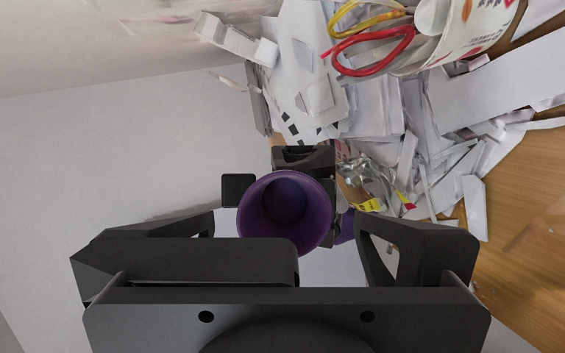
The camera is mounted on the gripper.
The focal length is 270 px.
hmm, the snack bag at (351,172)... left of my hand or right?
Answer:
Compared with the jaws, the snack bag is off to the right.
the depth at the purple cup?
Answer:
Judging by eye, the purple cup is 24.4 cm from the camera.
how much the gripper must go left-right, up-down and front-back for touching the white foam offcut at (479,227)?
Answer:
Using the gripper's own axes, the move from the fingertips to the white foam offcut at (479,227) is 25.6 cm right, 9.8 cm down and 15.7 cm forward.
Is the red handled scissors at (385,35) at a distance of less than 52 cm from the tips of the gripper fingers?
Answer:
Yes
